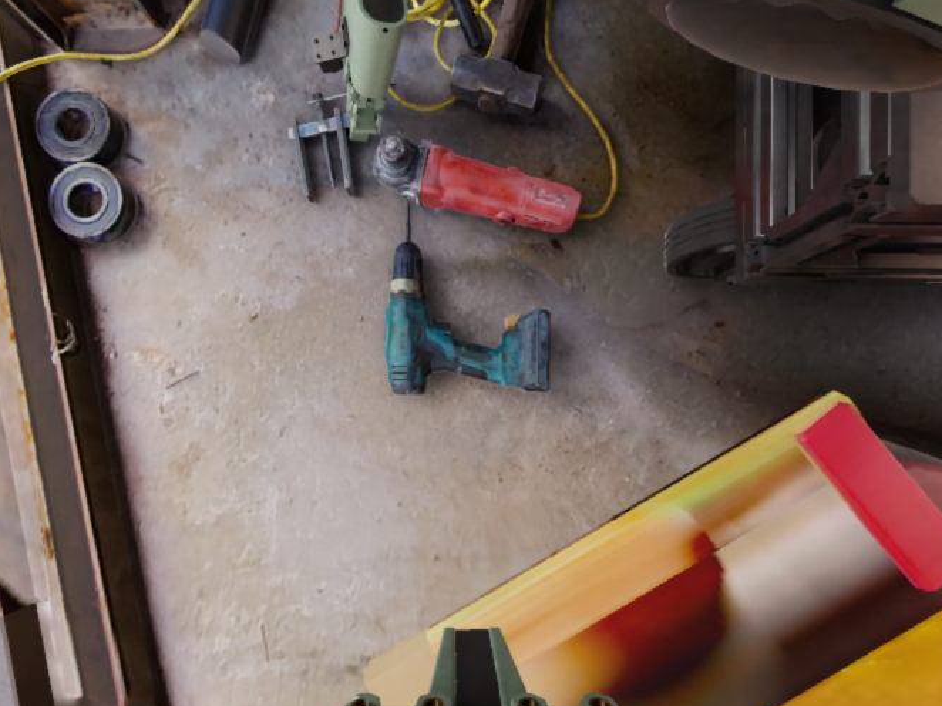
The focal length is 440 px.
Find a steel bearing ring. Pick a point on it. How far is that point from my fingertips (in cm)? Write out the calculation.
Where the fingertips would meet: pixel (472, 658), depth ≈ 17.5 cm
Steel bearing ring: pixel (114, 205), depth ≈ 56.9 cm
Ahead = object depth − fingertip depth = 56.9 − 17.5 = 39.4 cm
Right of the fingertips ≈ -44.6 cm
Down from the fingertips ≈ -36.0 cm
Straight-line distance = √(ahead² + right² + down²) = √(39.4² + (-44.6)² + (-36.0)²) = 69.6 cm
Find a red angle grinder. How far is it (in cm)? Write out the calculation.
Location: (454, 175)
Opposite edges: (374, 157), (574, 219)
Span in pixels = √((574 − 374)² + (219 − 157)²) = 209 px
Physical span ≈ 25.1 cm
Depth = focal length × physical span / span in pixels = 440 × 25.1 / 209 = 52.8 cm
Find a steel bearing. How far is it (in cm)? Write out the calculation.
Location: (101, 130)
Opposite edges: (79, 88), (79, 162)
Span in pixels = 162 − 88 = 74 px
Physical span ≈ 9.7 cm
Depth = focal length × physical span / span in pixels = 440 × 9.7 / 74 = 57.7 cm
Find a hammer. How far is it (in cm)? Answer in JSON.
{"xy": [497, 86], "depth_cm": 54.8}
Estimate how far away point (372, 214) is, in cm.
59.1
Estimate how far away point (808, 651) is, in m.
0.29
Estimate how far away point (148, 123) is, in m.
0.60
